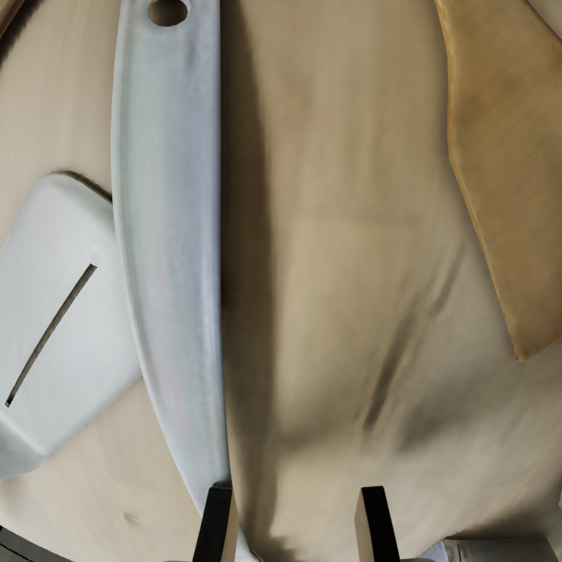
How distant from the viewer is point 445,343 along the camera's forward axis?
98 mm

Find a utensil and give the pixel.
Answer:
[185,168]

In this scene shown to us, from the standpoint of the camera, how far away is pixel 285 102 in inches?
3.04

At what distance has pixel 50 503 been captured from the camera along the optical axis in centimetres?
15.1

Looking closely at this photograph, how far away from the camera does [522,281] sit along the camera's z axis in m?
0.09

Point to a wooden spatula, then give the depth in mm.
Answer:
(512, 83), 64 mm

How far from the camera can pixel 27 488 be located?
149 millimetres

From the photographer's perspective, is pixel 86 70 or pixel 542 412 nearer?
pixel 86 70

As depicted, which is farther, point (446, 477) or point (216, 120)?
point (446, 477)

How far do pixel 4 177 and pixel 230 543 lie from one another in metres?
0.13

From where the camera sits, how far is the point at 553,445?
0.383 ft

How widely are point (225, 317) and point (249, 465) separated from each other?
63 millimetres

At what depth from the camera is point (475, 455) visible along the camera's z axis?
0.12 m

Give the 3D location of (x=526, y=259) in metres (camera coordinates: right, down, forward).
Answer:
(0.069, -0.005, 0.082)

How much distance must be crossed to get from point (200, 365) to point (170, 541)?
14.6 centimetres

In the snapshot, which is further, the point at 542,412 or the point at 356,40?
the point at 542,412

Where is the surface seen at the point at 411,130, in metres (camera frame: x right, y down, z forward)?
(0.033, -0.038, 0.078)

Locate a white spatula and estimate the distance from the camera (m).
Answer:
(81,354), 0.102 m

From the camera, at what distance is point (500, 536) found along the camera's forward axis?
147 mm

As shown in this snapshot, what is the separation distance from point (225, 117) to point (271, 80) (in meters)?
0.01
